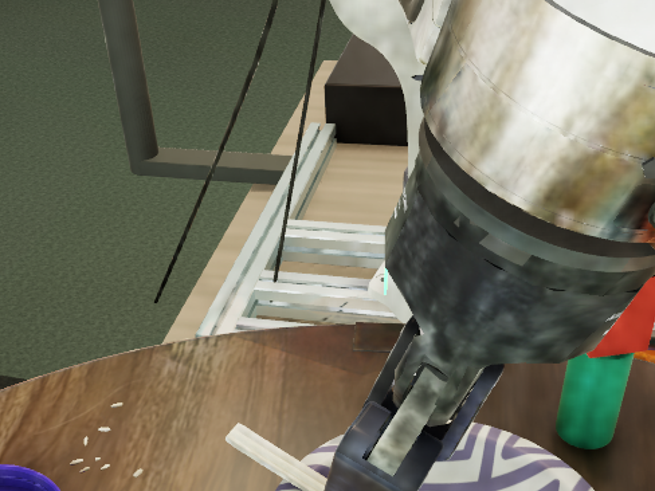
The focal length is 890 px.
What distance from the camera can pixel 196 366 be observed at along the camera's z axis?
1.691 feet

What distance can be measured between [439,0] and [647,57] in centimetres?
6.6

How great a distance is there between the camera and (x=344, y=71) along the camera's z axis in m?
1.319

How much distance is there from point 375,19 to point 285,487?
15.41 inches

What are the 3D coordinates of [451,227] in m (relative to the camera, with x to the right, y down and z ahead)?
(0.033, -0.004, 0.244)

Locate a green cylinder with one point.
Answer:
[585,401]

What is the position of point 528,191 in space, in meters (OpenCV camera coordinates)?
(0.048, -0.012, 0.217)

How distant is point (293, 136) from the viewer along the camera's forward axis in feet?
4.466

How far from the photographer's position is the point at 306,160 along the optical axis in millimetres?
1209

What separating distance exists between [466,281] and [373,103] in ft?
3.466

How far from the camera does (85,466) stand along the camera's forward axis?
1.476 ft

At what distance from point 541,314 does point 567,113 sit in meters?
0.064

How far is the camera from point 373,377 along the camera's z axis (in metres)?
0.503

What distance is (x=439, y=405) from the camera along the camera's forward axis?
268 millimetres

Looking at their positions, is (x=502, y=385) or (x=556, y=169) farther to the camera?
(x=502, y=385)

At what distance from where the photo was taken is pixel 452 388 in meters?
0.265
